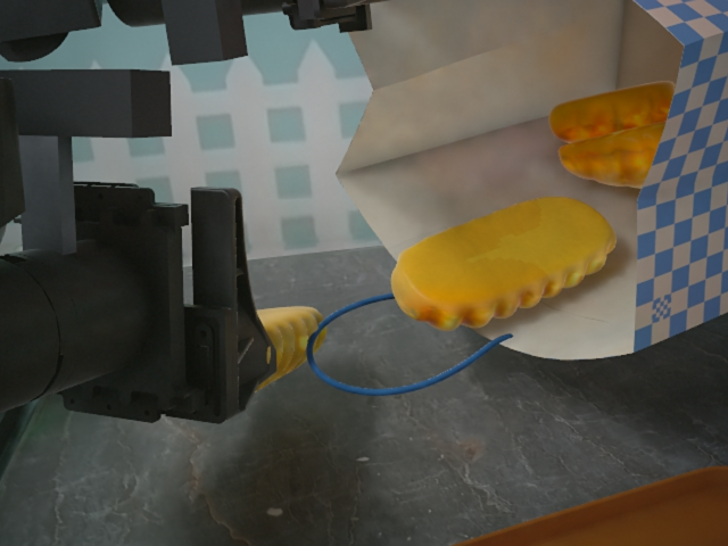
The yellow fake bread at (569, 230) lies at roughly 59.0 centimeters from the camera.
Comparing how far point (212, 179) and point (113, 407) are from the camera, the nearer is point (113, 407).
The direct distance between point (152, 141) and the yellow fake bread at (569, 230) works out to 42.0 centimeters.
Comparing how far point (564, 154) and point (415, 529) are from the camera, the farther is point (564, 154).
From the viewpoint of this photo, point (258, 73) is 85.3 centimeters away.
